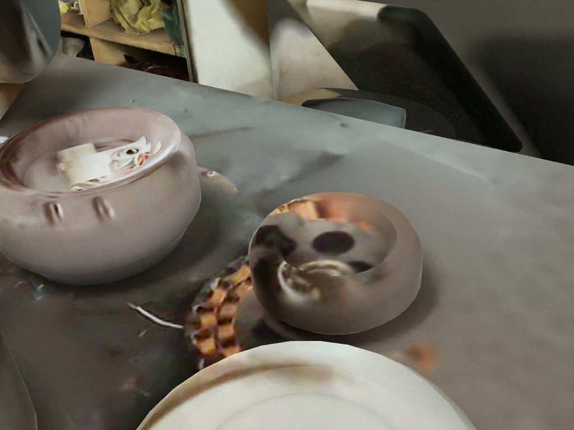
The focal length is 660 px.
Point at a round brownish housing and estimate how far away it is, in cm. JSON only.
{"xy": [102, 214], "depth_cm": 43.0}
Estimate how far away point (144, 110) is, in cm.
53.3
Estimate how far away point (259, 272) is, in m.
0.42
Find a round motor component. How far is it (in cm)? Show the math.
Pixel: (316, 284)
Edges: (249, 263), (422, 263)
Size in pixels = 422 − 249 = 173 px
Actual size ≈ 11.0 cm
Depth = focal length × actual size / size in pixels = 660 × 11.0 / 173 = 42.0 cm
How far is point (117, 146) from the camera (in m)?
0.52
